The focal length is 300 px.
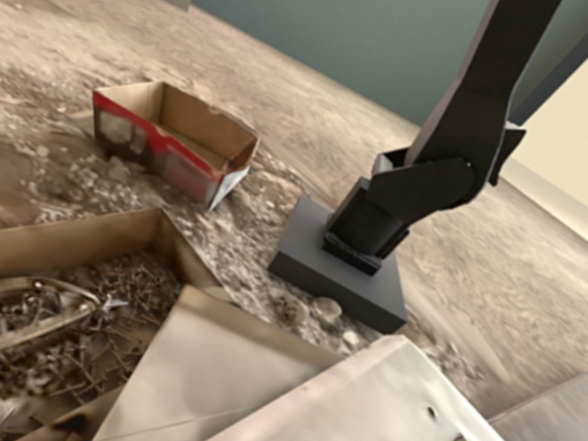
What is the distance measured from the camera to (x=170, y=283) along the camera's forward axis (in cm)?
22.2

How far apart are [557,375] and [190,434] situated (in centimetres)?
52.9

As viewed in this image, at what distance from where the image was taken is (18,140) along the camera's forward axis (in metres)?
0.27

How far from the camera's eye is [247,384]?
0.12 meters

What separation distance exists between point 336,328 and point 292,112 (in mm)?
734

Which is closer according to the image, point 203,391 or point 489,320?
point 203,391

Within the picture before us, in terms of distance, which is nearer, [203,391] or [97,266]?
[203,391]

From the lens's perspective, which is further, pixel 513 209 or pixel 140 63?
pixel 513 209

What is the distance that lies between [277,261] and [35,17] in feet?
2.11

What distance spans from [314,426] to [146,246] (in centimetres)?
19.3

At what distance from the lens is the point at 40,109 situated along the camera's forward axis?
1.128ft

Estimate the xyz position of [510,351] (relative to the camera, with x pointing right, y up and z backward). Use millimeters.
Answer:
(275, -182, -422)

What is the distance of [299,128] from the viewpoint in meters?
0.80

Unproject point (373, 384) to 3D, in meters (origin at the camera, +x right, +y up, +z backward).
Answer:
(0.039, -0.088, -0.153)

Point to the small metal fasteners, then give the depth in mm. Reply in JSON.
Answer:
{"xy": [92, 369], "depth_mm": 143}

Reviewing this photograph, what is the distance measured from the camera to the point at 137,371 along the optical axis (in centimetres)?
10.5

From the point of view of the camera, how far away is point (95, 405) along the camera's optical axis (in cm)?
10.5

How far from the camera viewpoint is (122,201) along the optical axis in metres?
0.27
